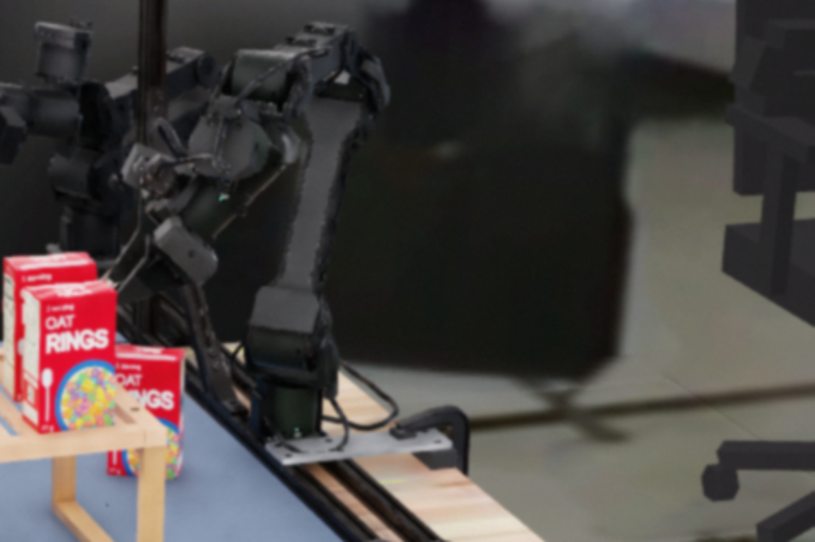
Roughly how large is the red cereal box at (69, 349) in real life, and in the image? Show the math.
Physical size ≈ 12.9 cm
Endpoints: (68, 430), (70, 283)
Size in pixels = √((70 − 68)² + (430 − 283)²) = 147 px
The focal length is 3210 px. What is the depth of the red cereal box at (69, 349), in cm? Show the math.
Depth = focal length × physical size / size in pixels = 3210 × 12.9 / 147 = 281.7 cm
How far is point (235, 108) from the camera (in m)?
2.907
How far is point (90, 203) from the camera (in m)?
3.783
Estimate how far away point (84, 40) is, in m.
3.665
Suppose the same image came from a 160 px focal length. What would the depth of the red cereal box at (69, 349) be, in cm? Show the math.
Depth = focal length × physical size / size in pixels = 160 × 12.9 / 147 = 14.0 cm
